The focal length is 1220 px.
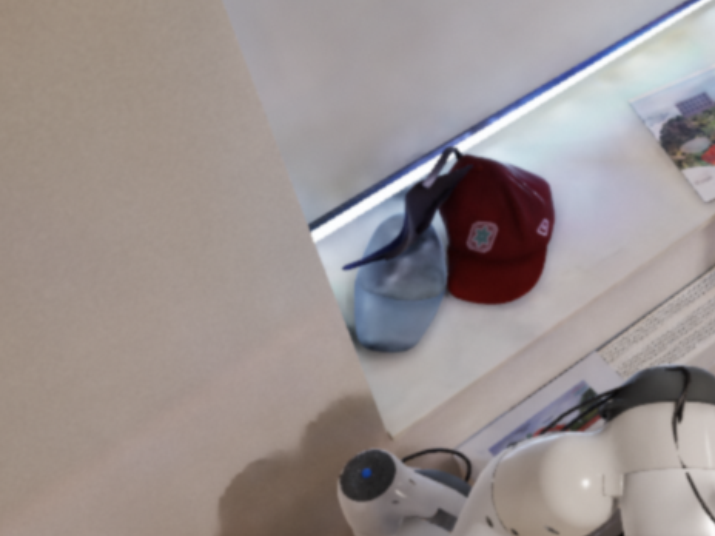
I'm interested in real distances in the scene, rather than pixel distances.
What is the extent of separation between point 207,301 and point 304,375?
24.8 centimetres

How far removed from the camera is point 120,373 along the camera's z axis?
1469mm

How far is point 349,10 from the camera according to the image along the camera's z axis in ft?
5.997

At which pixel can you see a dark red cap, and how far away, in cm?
(496, 270), 198.4 cm

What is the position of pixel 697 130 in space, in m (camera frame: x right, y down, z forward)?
(0.600, -0.243, 2.092)

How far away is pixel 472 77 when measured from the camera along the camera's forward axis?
2.064m

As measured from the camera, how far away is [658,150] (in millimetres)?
2088

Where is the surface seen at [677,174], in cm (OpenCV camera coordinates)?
(55.0, -16.0, 204.7)

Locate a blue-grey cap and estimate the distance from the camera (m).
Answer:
(402, 307), 1.961 m

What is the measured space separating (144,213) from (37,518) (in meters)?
0.461

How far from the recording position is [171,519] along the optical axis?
5.626 ft

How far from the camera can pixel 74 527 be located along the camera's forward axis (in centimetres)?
161.0

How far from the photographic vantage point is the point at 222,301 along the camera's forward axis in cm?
148.2

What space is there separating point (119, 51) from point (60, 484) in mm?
606

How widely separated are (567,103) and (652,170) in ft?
0.740

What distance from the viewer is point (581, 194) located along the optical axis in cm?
206.4
